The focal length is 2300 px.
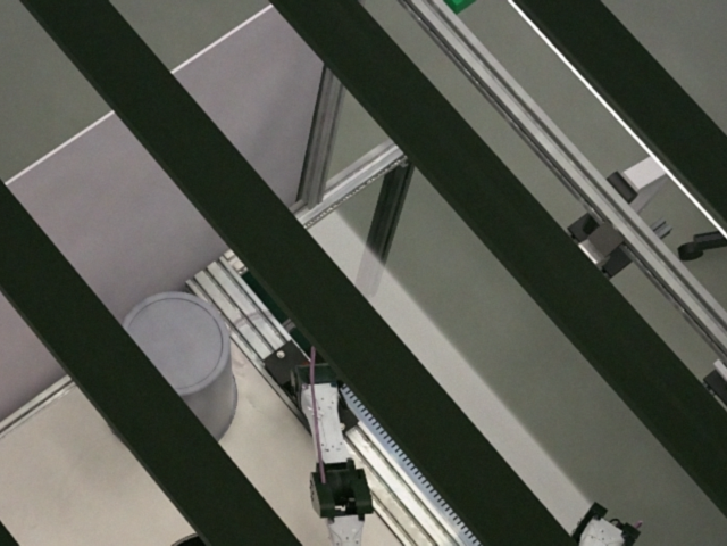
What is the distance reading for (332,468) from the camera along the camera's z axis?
3954 mm

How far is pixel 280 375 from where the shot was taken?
13.910 ft

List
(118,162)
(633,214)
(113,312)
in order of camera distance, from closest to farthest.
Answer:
1. (633,214)
2. (118,162)
3. (113,312)

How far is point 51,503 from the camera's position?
412.0 cm

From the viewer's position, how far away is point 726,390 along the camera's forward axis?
4339mm

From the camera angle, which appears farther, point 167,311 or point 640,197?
point 640,197

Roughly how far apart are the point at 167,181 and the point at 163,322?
30.1 centimetres

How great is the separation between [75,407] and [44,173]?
34.81 inches

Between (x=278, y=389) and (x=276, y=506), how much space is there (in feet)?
0.738

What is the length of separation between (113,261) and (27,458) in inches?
17.83

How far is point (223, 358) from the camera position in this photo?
3.967 meters

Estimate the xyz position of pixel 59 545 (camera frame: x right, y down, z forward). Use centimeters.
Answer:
(-54.1, 48.5, 409.2)

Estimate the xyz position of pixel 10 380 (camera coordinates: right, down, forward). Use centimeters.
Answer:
(-62.4, 19.0, 406.4)

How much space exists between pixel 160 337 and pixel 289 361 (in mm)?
356

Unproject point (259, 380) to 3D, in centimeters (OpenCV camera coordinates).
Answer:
(-19.2, 19.9, 425.3)

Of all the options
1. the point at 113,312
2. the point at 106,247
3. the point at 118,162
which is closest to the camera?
the point at 118,162

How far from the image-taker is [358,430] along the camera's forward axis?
424.7 cm

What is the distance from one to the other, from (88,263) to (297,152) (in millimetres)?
500

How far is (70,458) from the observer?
415.6 cm

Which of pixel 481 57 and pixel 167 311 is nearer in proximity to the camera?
pixel 481 57

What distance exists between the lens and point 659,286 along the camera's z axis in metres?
3.346

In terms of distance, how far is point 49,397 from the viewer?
4.244 meters
